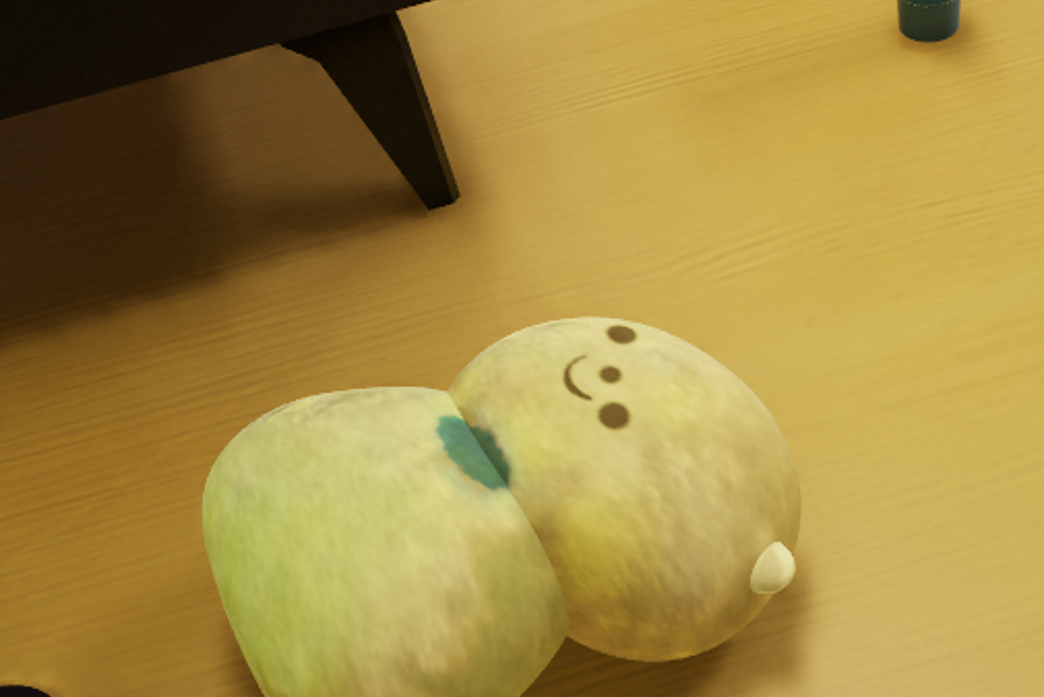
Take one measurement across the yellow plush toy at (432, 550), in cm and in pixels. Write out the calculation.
True size ≈ 19.4 cm
Edge pixels: (227, 615), (785, 440)
Apparent size = √((785 - 227)² + (615 - 440)²) = 585 px
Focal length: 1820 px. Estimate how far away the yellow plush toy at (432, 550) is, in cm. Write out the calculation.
Distance from the camera = focal length × true size / apparent size = 1820 × 19.4 / 585 = 60.4 cm
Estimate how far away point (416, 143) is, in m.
0.832
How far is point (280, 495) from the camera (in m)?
0.600
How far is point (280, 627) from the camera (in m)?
0.577
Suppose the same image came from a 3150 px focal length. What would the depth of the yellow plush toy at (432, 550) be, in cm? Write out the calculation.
Distance from the camera = focal length × true size / apparent size = 3150 × 19.4 / 585 = 104.5 cm
